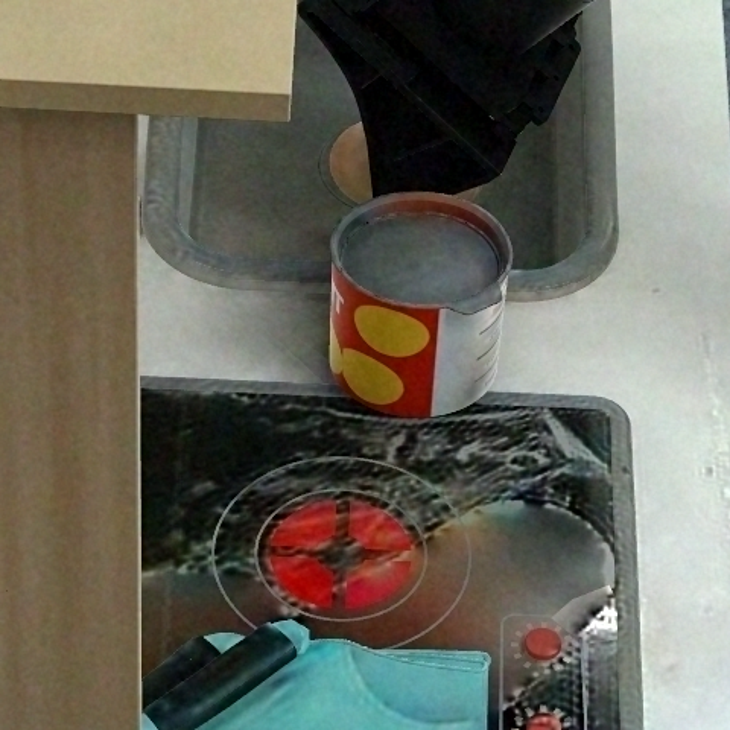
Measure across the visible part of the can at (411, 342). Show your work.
True span ≈ 6.2 cm
Edges: (330, 336), (498, 349)
Span in pixels = √((498 − 330)² + (349 − 336)²) = 169 px
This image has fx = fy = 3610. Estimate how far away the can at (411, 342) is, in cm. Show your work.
Depth = focal length × true span ÷ span in pixels = 3610 × 6.2 ÷ 169 = 132.4 cm
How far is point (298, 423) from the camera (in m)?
1.315
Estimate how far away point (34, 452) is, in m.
0.914
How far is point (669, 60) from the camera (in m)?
1.474
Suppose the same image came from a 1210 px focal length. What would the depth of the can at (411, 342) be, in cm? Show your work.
Depth = focal length × true span ÷ span in pixels = 1210 × 6.2 ÷ 169 = 44.4 cm
